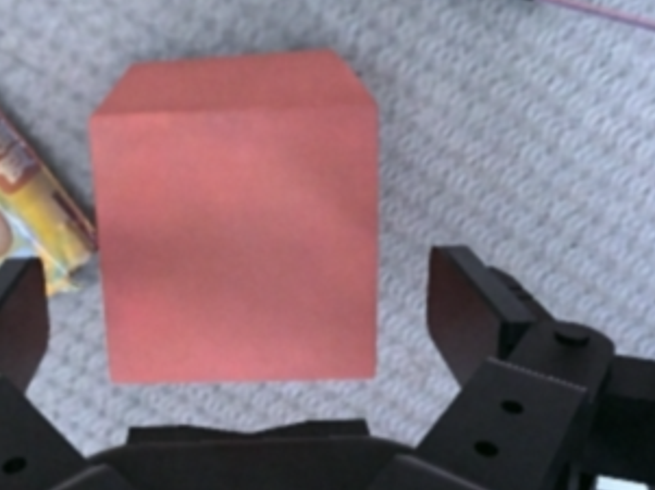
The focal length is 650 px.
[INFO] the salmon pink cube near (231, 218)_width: 71 millimetres
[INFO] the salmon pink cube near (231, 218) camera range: 164 millimetres
